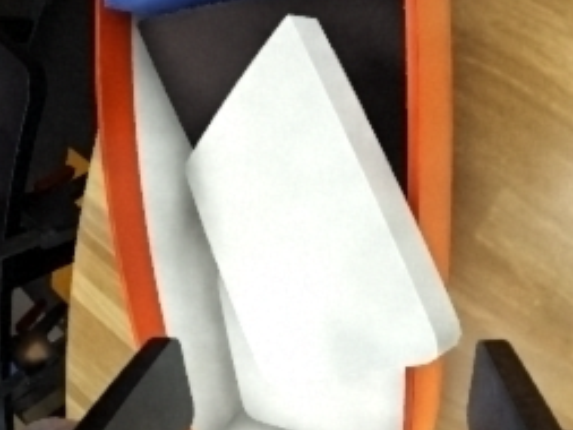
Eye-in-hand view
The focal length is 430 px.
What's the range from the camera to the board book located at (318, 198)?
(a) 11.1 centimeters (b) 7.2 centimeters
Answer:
a
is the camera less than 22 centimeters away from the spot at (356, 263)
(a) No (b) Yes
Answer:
b
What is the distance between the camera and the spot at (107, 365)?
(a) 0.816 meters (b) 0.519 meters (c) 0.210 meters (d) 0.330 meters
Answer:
d
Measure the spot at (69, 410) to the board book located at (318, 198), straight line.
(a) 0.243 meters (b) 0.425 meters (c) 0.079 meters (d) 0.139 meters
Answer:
b
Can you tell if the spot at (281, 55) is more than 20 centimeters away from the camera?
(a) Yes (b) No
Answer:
b
